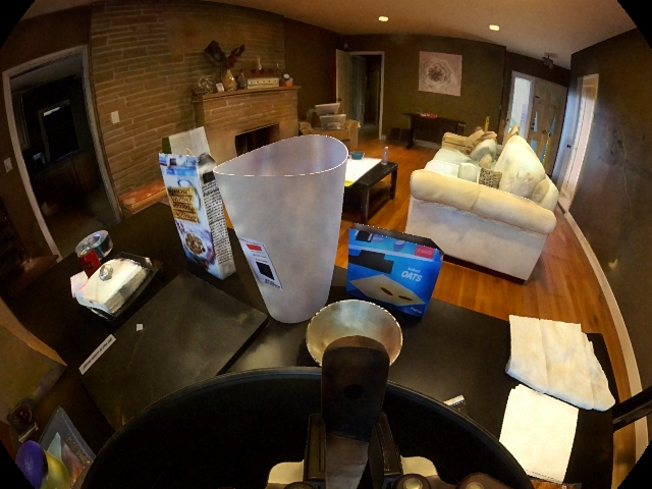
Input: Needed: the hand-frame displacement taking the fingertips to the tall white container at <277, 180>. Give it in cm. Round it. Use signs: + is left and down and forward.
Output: [+7, -14, +22]
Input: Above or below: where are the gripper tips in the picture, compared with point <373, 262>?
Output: below
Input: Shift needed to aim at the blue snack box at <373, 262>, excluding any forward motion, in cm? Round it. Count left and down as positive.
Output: [-8, -1]
